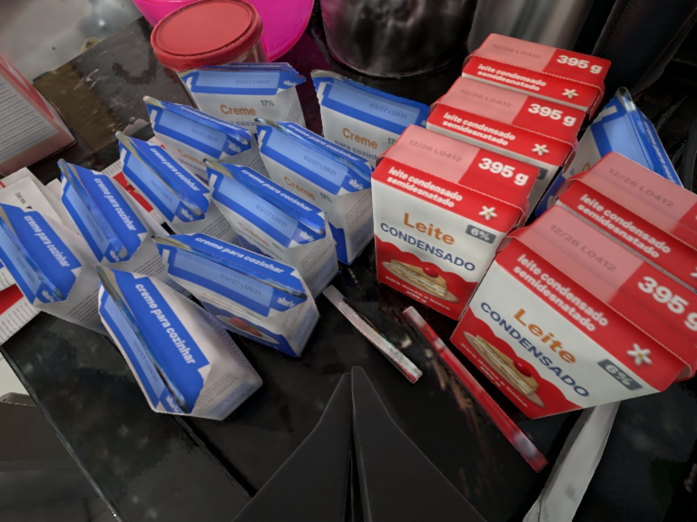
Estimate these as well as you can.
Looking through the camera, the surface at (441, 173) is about 157mm away.
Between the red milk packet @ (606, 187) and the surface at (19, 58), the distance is 1111mm.
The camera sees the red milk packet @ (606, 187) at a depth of 144mm.
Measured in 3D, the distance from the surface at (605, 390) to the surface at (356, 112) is 192mm.
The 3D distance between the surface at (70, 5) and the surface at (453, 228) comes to 1081mm.
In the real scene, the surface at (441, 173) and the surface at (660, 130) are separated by 282mm, point to point.
